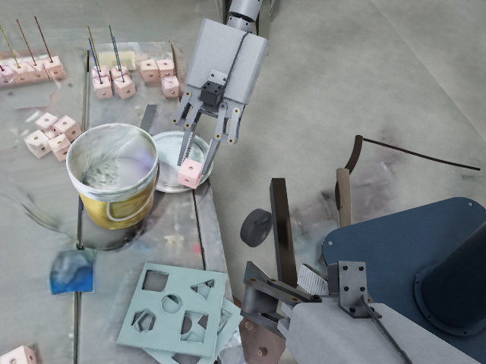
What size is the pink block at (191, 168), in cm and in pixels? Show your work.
Real size ≈ 4.0 cm
Edge pixels: (185, 185), (195, 160)
Size in pixels = √((195 - 185)² + (185 - 160)²) = 27 px
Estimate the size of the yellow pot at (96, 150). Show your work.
Real size ≈ 15.8 cm
Edge pixels: (96, 126), (142, 219)
Size in pixels = √((142 - 96)² + (219 - 126)²) = 104 px
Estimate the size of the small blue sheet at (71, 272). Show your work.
Real size ≈ 6.6 cm
Edge pixels: (70, 291), (73, 248)
Size in pixels = √((73 - 70)² + (291 - 248)²) = 43 px
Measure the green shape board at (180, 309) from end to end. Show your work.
Real size ≈ 12.4 cm
Edge pixels: (130, 303), (219, 315)
Size in pixels = √((219 - 130)² + (315 - 303)²) = 90 px
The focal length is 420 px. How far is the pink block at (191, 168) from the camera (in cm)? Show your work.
Depth = focal length · real size / size in pixels = 420 · 4.0 / 27 = 62.2 cm
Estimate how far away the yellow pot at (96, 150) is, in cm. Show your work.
Depth = focal length · real size / size in pixels = 420 · 15.8 / 104 = 63.8 cm
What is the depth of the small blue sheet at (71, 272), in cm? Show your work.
Depth = focal length · real size / size in pixels = 420 · 6.6 / 43 = 64.5 cm
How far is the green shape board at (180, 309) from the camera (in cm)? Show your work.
Depth = focal length · real size / size in pixels = 420 · 12.4 / 90 = 57.9 cm
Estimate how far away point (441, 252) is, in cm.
114.2
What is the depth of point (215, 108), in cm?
61.0
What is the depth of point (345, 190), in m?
1.528
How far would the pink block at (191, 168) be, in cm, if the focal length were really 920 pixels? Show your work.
Depth = focal length · real size / size in pixels = 920 · 4.0 / 27 = 136.3 cm
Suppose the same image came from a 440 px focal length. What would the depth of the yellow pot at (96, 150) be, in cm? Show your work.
Depth = focal length · real size / size in pixels = 440 · 15.8 / 104 = 66.8 cm
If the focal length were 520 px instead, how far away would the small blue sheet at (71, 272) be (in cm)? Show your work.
Depth = focal length · real size / size in pixels = 520 · 6.6 / 43 = 79.8 cm
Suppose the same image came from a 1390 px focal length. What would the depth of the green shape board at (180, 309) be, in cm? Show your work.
Depth = focal length · real size / size in pixels = 1390 · 12.4 / 90 = 191.5 cm
